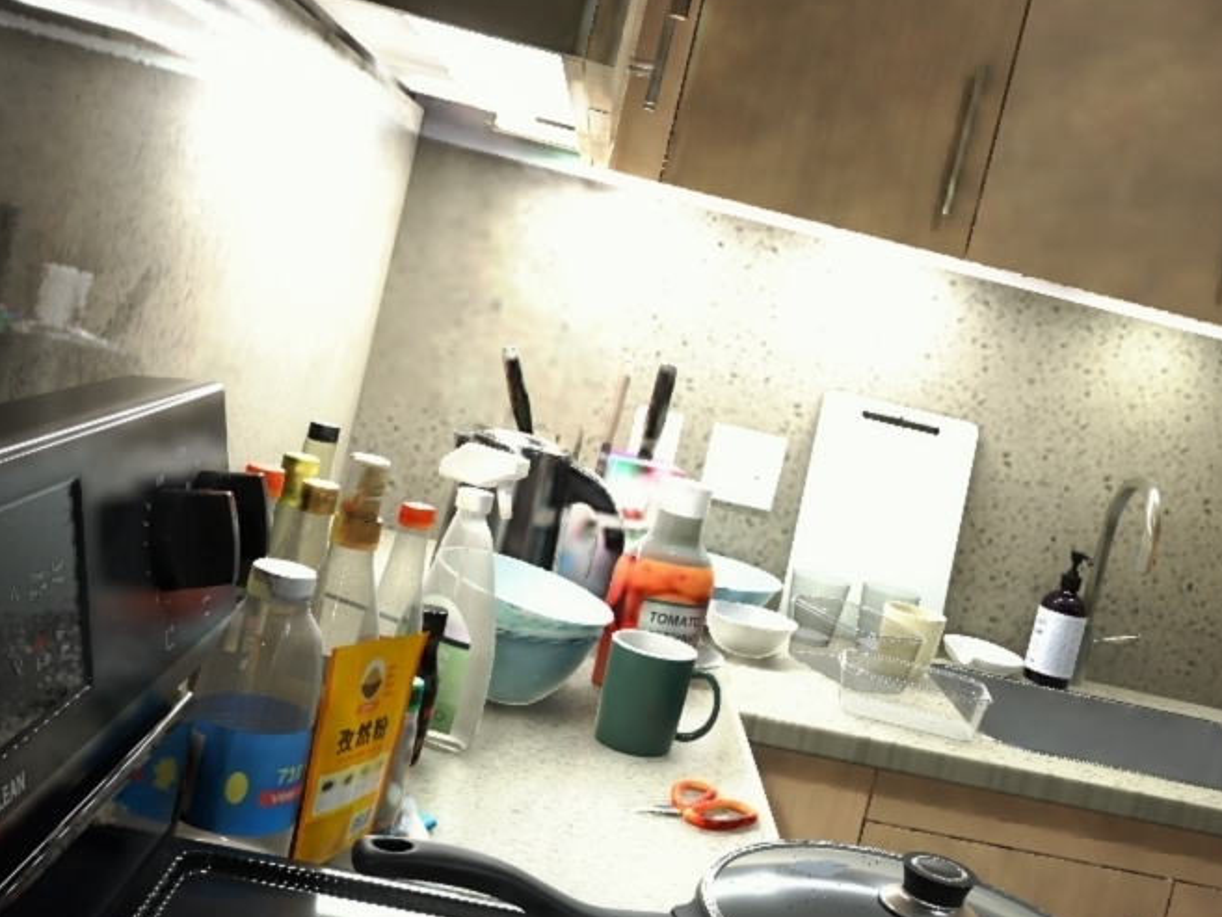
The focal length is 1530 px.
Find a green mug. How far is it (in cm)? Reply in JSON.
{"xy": [668, 664], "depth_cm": 152.0}
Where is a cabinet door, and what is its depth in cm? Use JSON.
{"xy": [889, 17], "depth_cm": 203.0}
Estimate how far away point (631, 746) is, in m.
1.523
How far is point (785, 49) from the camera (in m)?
2.017
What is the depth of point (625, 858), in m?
1.256
